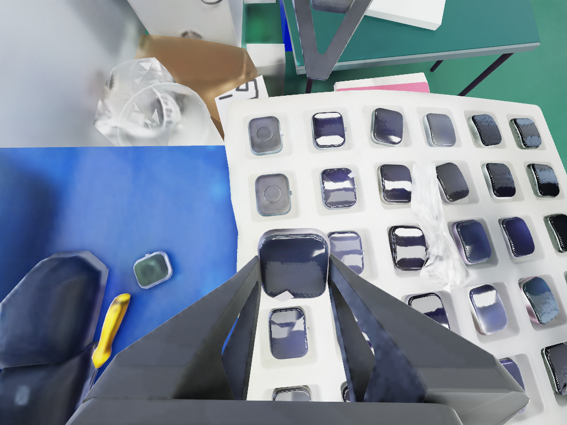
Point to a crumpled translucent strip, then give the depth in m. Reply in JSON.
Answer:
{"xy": [427, 206], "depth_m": 0.213}

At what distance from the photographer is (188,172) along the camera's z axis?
0.883 feet

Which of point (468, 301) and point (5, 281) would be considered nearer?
point (468, 301)

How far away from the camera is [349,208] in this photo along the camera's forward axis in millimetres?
219

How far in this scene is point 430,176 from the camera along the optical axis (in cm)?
22.2

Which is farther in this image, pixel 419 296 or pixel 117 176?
pixel 117 176

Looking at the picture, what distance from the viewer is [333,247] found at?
20.6cm

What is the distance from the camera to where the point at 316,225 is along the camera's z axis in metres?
0.209

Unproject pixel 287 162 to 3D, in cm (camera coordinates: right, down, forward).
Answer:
(0.5, -5.9, 22.2)

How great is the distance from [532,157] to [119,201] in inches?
22.77

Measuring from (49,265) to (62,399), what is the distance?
0.149 m

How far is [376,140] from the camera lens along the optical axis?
232mm

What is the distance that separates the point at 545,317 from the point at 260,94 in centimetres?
77.0

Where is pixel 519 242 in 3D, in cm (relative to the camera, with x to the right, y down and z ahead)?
(28.6, 3.7, 23.0)

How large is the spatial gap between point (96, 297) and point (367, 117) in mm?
417

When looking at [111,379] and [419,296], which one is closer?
[111,379]

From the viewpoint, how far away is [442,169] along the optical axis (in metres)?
0.233

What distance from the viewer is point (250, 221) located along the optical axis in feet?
0.690

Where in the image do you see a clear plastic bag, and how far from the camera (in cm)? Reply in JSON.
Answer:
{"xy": [140, 68], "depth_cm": 48.7}
